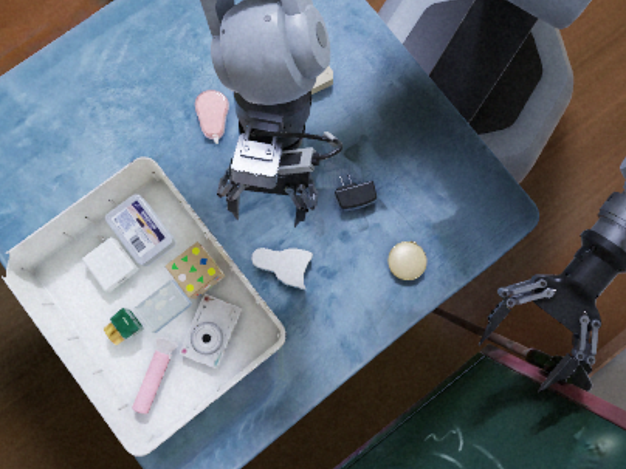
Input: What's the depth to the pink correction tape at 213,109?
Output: 91.3 cm
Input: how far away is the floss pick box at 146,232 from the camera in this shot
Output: 86.0 cm
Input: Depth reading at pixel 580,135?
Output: 168.5 cm
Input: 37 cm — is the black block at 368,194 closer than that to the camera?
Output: No
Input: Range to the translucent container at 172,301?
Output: 85.1 cm
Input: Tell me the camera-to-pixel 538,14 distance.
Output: 89.2 cm
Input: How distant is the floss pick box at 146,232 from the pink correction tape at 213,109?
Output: 21.3 cm
